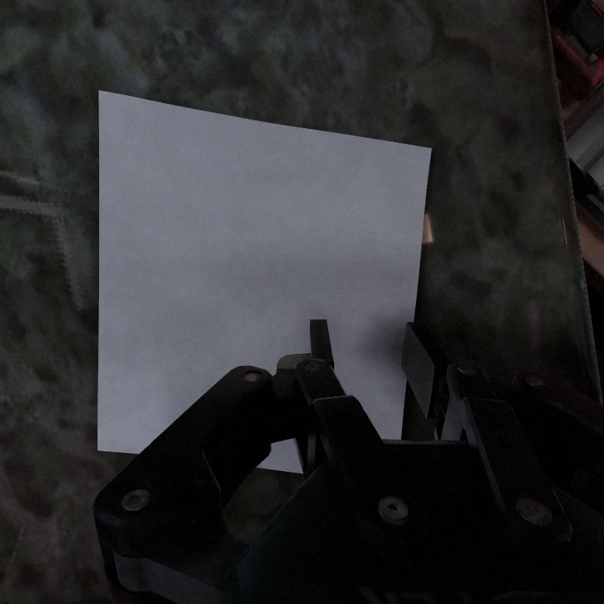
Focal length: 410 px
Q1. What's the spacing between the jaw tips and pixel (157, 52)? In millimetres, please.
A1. I estimate 162 mm.

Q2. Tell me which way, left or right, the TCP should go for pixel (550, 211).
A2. Pixel (550, 211)? right.

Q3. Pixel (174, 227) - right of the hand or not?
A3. nope

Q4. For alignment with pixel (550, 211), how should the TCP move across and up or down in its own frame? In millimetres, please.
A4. It's 89 mm right and 49 mm up.

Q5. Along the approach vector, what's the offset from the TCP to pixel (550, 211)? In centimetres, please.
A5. I'd say 3.2 cm.

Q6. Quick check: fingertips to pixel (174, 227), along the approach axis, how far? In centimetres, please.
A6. 3.7 cm in the pointing direction.

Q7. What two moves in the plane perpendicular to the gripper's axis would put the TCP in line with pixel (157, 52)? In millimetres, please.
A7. You'd move 91 mm left and 118 mm up.

